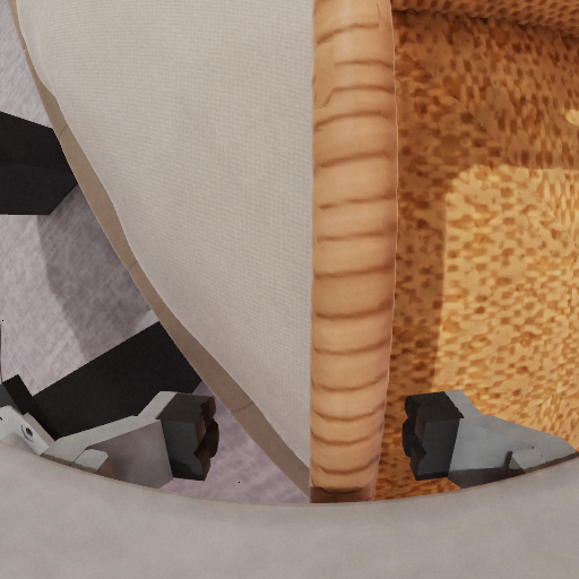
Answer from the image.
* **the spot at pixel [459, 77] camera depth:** 13.9 cm
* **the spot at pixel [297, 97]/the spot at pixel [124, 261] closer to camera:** the spot at pixel [297, 97]
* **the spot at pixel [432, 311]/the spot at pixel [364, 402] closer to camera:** the spot at pixel [364, 402]
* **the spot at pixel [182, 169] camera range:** 19.8 cm
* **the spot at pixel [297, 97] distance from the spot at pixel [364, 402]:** 16.6 cm
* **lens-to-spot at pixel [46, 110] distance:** 39.2 cm
